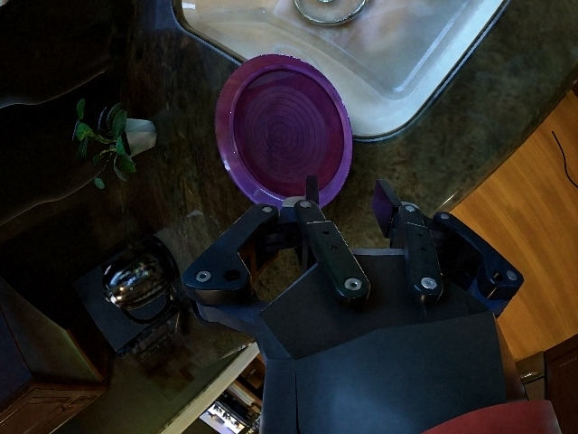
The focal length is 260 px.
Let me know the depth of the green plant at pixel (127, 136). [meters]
0.382 meters

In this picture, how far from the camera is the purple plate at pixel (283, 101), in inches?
10.3 inches

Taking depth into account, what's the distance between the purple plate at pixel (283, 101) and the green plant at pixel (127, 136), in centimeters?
30.6 centimeters

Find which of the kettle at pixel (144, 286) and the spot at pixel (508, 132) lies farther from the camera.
The kettle at pixel (144, 286)

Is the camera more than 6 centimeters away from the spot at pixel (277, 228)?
Yes

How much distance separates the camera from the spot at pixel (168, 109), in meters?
0.390 meters

